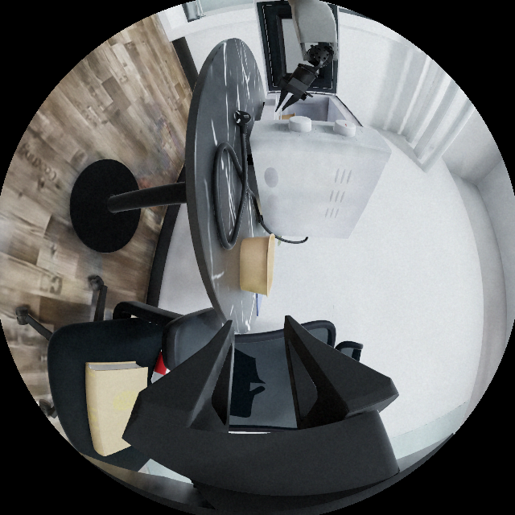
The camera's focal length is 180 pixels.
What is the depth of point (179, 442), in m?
0.03
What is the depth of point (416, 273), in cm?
78.9
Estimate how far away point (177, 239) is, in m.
1.03
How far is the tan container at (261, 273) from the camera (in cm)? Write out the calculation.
Physical size ≈ 10.0 cm
Edge pixels: (257, 236), (257, 293)
Size in pixels = 293 - 236 = 57 px
Distance = focal length * physical size / size in pixels = 180 * 10.0 / 57 = 31.6 cm
